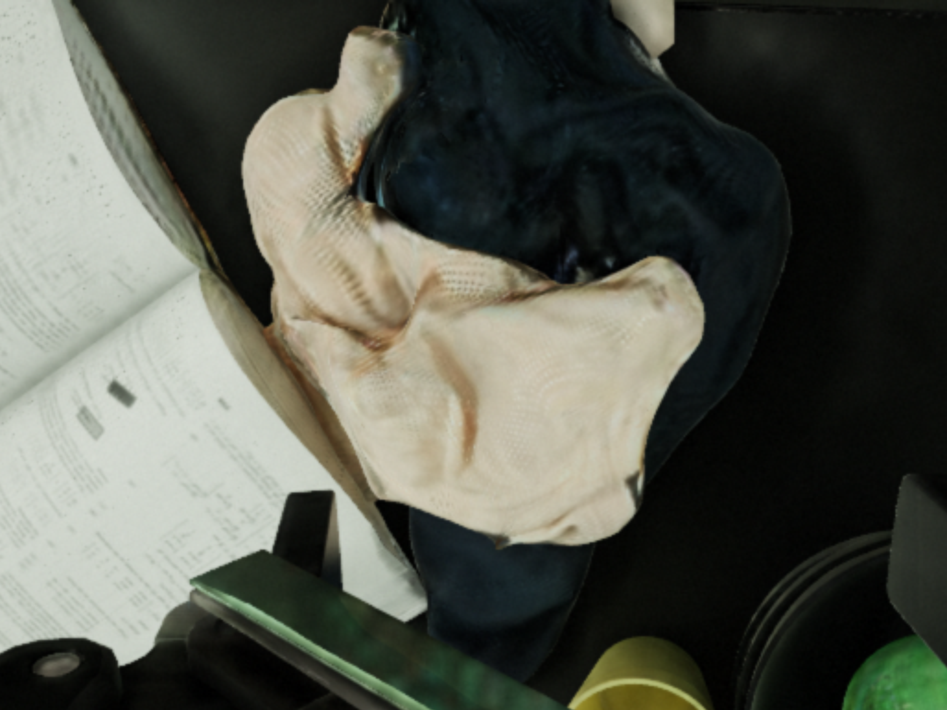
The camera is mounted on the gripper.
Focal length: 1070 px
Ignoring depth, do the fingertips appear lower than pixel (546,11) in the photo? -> Yes
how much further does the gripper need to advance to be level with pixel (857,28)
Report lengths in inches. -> 13.4 in
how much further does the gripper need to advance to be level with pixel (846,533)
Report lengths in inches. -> 11.7 in
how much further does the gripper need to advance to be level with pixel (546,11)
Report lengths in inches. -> 13.3 in
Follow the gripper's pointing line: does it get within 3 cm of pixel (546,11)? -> No
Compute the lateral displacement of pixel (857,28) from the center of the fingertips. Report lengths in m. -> Right 0.166 m
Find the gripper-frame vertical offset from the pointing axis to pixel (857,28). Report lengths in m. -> Up 0.072 m
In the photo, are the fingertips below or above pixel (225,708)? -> Above
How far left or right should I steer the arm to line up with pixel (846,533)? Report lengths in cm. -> Right 17.5 cm
